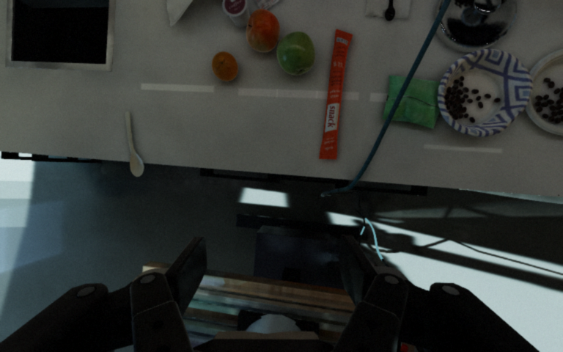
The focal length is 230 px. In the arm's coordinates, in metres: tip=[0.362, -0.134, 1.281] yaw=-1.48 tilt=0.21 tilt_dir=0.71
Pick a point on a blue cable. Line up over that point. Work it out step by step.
Blue cable: pixel (443, 6)
Where the gripper would land: (305, 177)
Offset right in the image ~ 0.206 m
Offset up in the image ~ 0.270 m
Image right, in the arm's axes = (cos(yaw), sin(yaw)) = (cos(-1.48), sin(-1.48)) = (0.091, -0.996)
Image up, in the arm's axes = (-sin(yaw), cos(yaw)) = (0.996, 0.091)
Move = offset right * image right + offset up * image up = 0.206 * (0.091, -0.996) + 0.270 * (0.996, 0.091) = (0.288, -0.181) m
New position = tip + move = (0.362, -0.134) + (0.288, -0.181) = (0.650, -0.315) m
Length of the move = sqrt(0.288**2 + (-0.181)**2) = 0.340 m
Lined up already (within 0.02 m)? 0.340 >= 0.02, so no
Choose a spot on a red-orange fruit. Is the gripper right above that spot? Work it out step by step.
Red-orange fruit: pixel (267, 34)
Where the gripper would land: (305, 177)
Offset right in the image ~ -0.055 m
Offset up in the image ~ 0.296 m
Image right, in the arm's axes = (cos(yaw), sin(yaw)) = (cos(-1.48), sin(-1.48)) = (0.091, -0.996)
Image up, in the arm's axes = (-sin(yaw), cos(yaw)) = (0.996, 0.091)
Move = offset right * image right + offset up * image up = -0.055 * (0.091, -0.996) + 0.296 * (0.996, 0.091) = (0.290, 0.082) m
New position = tip + move = (0.362, -0.134) + (0.290, 0.082) = (0.652, -0.052) m
Length of the move = sqrt(0.290**2 + 0.082**2) = 0.301 m
Lined up (within 0.02 m)? 0.301 >= 0.02, so no
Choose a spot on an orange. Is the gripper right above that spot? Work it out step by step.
Orange: pixel (225, 72)
Where the gripper would land: (305, 177)
Offset right in the image ~ -0.143 m
Offset up in the image ~ 0.236 m
Image right, in the arm's axes = (cos(yaw), sin(yaw)) = (cos(-1.48), sin(-1.48)) = (0.091, -0.996)
Image up, in the arm's axes = (-sin(yaw), cos(yaw)) = (0.996, 0.091)
Move = offset right * image right + offset up * image up = -0.143 * (0.091, -0.996) + 0.236 * (0.996, 0.091) = (0.222, 0.164) m
New position = tip + move = (0.362, -0.134) + (0.222, 0.164) = (0.584, 0.030) m
Length of the move = sqrt(0.222**2 + 0.164**2) = 0.276 m
Lined up (within 0.02 m)? 0.276 >= 0.02, so no
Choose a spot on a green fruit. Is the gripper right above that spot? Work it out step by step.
Green fruit: pixel (297, 63)
Where the gripper would land: (305, 177)
Offset right in the image ~ 0.000 m
Offset up in the image ~ 0.236 m
Image right, in the arm's axes = (cos(yaw), sin(yaw)) = (cos(-1.48), sin(-1.48)) = (0.091, -0.996)
Image up, in the arm's axes = (-sin(yaw), cos(yaw)) = (0.996, 0.091)
Move = offset right * image right + offset up * image up = 0.000 * (0.091, -0.996) + 0.236 * (0.996, 0.091) = (0.235, 0.021) m
New position = tip + move = (0.362, -0.134) + (0.235, 0.021) = (0.597, -0.113) m
Length of the move = sqrt(0.235**2 + 0.021**2) = 0.236 m
Lined up (within 0.02 m)? 0.236 >= 0.02, so no
